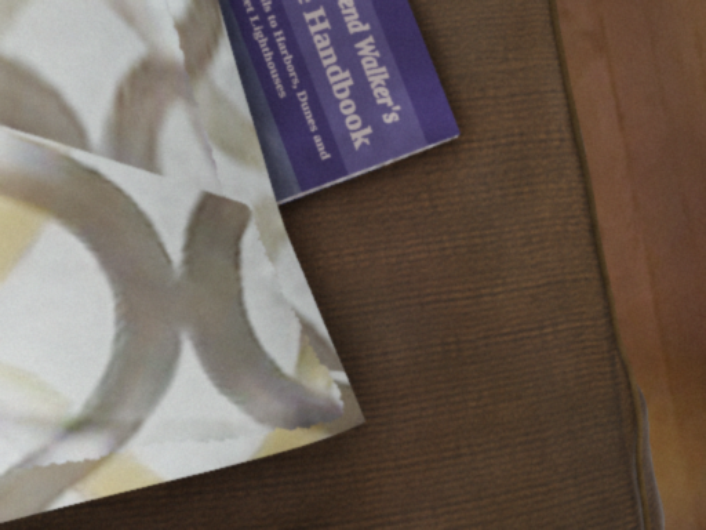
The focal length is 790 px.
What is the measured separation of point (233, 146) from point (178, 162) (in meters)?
0.031

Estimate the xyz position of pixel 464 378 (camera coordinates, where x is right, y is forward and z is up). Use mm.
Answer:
(53, 380, -54)

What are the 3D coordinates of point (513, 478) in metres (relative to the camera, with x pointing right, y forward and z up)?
(0.076, 0.375, -0.101)

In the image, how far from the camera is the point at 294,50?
0.380 meters

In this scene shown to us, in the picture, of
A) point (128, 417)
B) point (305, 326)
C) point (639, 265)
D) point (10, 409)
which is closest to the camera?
point (10, 409)

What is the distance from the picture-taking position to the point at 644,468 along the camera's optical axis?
1.348 feet

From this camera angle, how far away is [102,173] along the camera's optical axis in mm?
291

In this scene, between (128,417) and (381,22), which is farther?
(381,22)

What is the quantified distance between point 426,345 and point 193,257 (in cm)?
12.9

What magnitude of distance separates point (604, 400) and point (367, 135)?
0.172 m

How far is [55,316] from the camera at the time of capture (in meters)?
0.275

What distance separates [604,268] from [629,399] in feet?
0.214

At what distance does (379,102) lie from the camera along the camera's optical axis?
379mm

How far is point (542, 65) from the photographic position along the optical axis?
0.394m

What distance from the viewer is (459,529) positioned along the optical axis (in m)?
0.370

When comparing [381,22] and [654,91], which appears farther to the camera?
[654,91]

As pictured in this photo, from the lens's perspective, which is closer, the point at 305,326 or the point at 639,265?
the point at 305,326

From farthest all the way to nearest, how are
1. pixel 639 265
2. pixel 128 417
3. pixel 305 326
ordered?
pixel 639 265 > pixel 305 326 > pixel 128 417

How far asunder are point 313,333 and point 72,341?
100 millimetres

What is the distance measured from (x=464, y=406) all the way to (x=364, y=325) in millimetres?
61

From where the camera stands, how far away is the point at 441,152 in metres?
0.387

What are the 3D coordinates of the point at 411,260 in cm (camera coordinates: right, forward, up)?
(2.8, 38.3, 0.2)

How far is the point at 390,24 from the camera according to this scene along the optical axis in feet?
1.257
